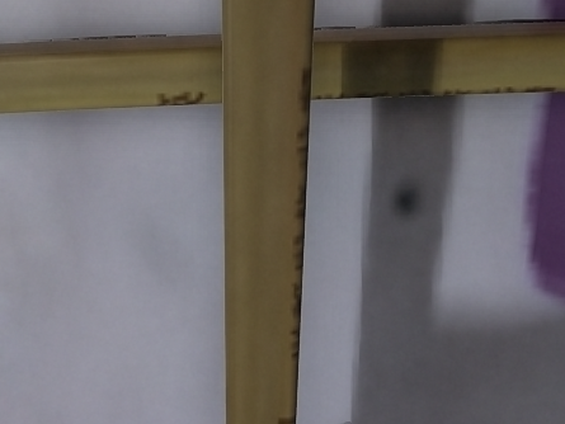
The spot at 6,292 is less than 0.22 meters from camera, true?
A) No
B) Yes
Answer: B
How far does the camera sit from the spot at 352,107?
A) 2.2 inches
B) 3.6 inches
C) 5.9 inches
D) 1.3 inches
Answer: B
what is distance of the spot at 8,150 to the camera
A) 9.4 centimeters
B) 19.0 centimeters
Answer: A
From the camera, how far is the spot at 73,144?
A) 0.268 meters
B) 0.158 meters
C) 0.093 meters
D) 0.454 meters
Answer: C
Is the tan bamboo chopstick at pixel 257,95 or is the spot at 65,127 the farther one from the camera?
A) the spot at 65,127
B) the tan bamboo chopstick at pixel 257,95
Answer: A
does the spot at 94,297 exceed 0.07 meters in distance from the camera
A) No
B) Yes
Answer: B
